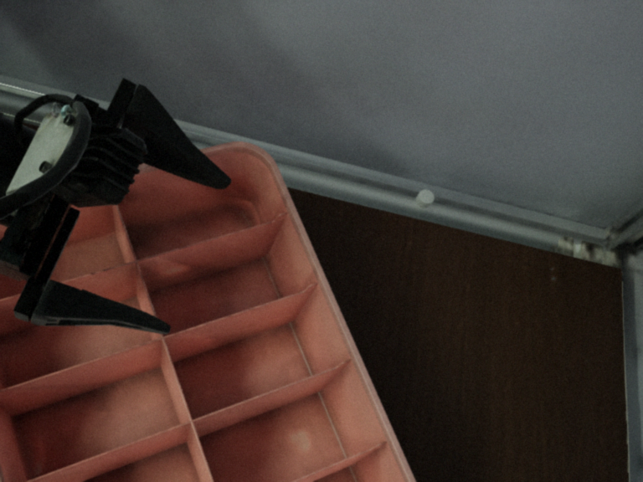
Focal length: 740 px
how far away is the spot at [417, 39] from the spot at [609, 434]
Measure in metres. Digits only. Answer: 0.35
dist the spot at [60, 289] to the spot at [381, 315]? Measure in metres. Digits only. Answer: 0.29
what depth is the spot at [381, 315] at
Measure in metres. Digits only. Answer: 0.61
Is it the spot at [609, 434] or the spot at [60, 289] that's farther from the camera? Answer: spot at [609, 434]
